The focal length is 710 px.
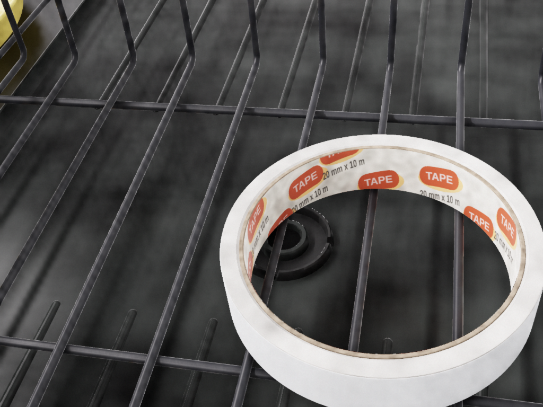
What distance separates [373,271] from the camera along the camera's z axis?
24.8 cm

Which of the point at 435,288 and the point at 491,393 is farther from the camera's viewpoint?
the point at 435,288

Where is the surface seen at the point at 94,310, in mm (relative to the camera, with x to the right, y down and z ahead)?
(-62, 38, 249)

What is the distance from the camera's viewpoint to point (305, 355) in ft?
0.574

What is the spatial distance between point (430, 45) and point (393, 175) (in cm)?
13.4

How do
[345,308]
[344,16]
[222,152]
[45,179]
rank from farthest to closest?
[344,16]
[45,179]
[222,152]
[345,308]

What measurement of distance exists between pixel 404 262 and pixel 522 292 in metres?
0.070

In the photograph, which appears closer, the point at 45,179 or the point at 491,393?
the point at 491,393

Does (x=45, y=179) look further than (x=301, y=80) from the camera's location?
No

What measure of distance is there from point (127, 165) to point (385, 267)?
0.122 m

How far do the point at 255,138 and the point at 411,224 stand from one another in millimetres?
82

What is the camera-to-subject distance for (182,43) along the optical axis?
0.369 meters

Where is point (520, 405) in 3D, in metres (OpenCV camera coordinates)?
(0.064, 0.052, 0.182)

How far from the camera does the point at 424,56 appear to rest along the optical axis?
1.109ft

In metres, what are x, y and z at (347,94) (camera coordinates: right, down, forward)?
(0.035, -0.050, 0.321)

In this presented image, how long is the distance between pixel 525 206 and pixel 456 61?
0.482ft

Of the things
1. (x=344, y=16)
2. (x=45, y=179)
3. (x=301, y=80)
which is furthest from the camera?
(x=344, y=16)

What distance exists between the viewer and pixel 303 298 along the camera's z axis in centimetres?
24.3

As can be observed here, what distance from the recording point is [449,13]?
1.190 ft

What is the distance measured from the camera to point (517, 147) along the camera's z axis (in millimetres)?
286

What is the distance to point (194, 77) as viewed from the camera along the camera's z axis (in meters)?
0.345

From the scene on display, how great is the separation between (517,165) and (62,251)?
18.0 centimetres

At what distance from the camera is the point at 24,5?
0.443 metres
